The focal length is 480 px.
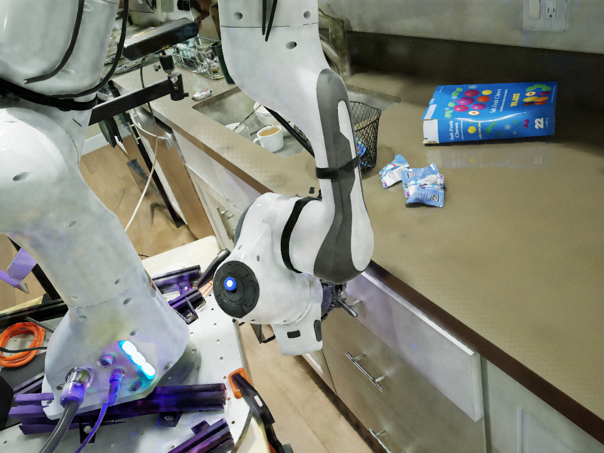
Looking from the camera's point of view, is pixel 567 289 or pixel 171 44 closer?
pixel 567 289

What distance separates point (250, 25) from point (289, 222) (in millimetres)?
229

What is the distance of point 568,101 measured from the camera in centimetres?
103.4

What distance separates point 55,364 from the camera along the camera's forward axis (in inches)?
25.32

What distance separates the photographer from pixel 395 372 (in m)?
0.953

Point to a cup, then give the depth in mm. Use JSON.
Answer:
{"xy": [272, 143], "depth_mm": 1646}

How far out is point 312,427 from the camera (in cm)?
160.2

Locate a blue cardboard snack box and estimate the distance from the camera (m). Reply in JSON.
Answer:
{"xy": [476, 120], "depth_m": 0.963}

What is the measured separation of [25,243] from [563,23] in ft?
3.424

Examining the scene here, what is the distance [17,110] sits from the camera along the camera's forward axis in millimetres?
518

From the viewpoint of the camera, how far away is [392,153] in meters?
1.048

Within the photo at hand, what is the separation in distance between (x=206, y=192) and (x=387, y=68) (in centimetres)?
78.7

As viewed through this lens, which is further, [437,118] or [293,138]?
[293,138]

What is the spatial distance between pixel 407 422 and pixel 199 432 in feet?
1.893

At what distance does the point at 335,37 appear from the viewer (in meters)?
1.499

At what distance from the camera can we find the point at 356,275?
59.5 centimetres

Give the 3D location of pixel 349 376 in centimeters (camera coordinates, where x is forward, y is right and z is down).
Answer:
(126.7, 12.6, 39.7)

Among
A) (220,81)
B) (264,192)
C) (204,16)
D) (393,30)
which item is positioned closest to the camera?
(264,192)

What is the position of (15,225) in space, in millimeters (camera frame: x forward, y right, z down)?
(465, -280, -1)

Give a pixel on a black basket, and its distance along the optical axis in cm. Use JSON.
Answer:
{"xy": [364, 156], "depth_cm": 106.0}
